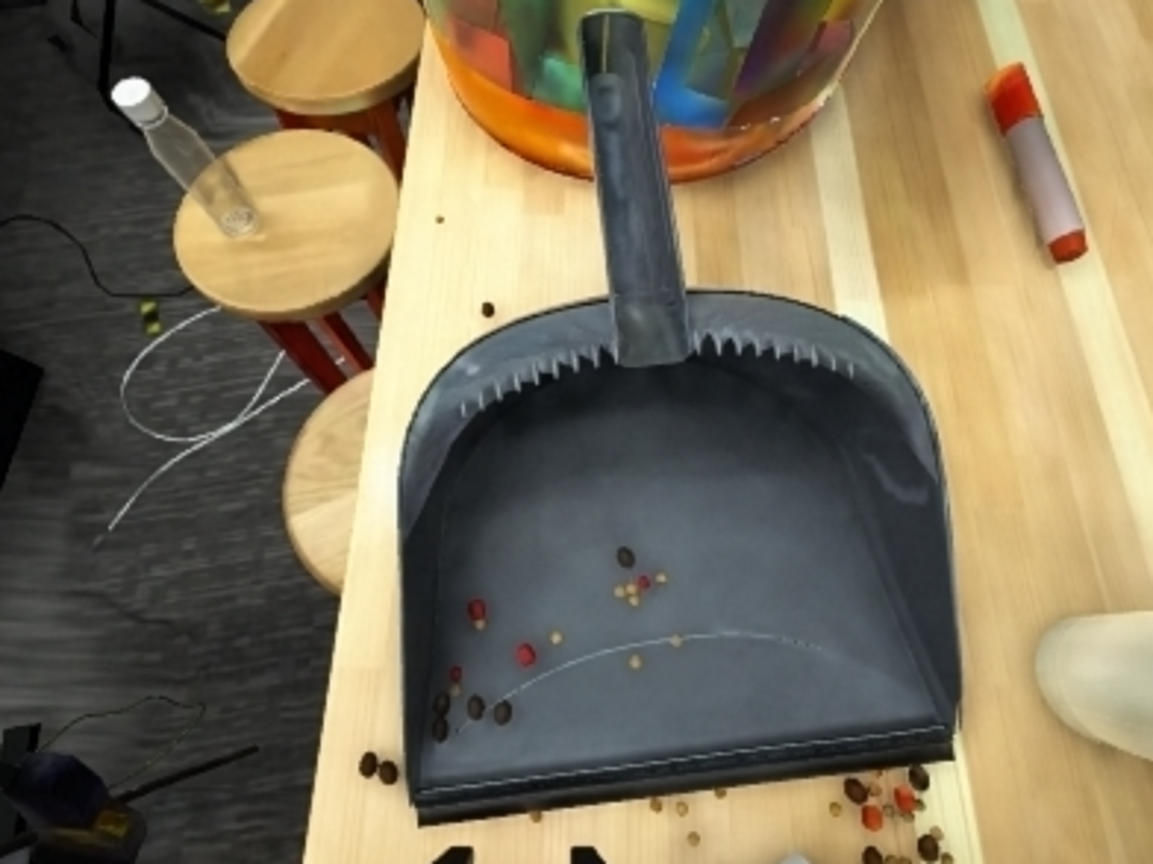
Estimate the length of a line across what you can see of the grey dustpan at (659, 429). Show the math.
Actual size ≈ 33.0 cm
Edge pixels: (624, 9), (690, 793)
Size in the image = √((690 - 624)² + (793 - 9)²) = 787 px
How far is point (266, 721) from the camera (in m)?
1.096
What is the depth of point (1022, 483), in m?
0.234
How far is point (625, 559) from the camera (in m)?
0.212
